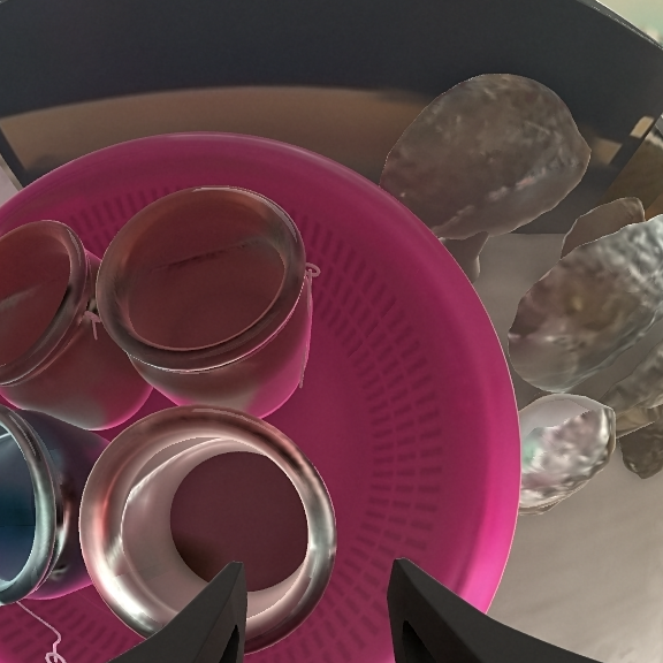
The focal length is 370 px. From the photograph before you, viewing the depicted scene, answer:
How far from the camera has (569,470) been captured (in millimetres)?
109

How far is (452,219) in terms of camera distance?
19.1cm

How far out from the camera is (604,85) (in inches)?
5.35

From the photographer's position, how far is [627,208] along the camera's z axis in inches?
6.84

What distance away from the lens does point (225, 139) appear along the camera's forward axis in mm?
165

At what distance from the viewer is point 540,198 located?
0.18m

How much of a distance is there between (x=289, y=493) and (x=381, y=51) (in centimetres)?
21.5

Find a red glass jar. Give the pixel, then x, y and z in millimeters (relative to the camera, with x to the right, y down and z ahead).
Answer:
(205, 290), at (-73, -24, 203)

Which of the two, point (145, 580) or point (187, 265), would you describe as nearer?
point (145, 580)

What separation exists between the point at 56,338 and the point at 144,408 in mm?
94

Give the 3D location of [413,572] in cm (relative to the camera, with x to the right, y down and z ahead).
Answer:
(1.8, 4.8, 6.3)

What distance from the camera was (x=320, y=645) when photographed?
113 millimetres

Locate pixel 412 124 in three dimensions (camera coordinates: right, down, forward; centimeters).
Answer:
(4.1, -9.9, 15.7)

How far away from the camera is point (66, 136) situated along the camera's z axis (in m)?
0.17

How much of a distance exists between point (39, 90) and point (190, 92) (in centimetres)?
10.0

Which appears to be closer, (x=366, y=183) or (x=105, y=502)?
(x=105, y=502)

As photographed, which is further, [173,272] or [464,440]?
[173,272]

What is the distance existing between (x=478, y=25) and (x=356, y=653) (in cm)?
25.8
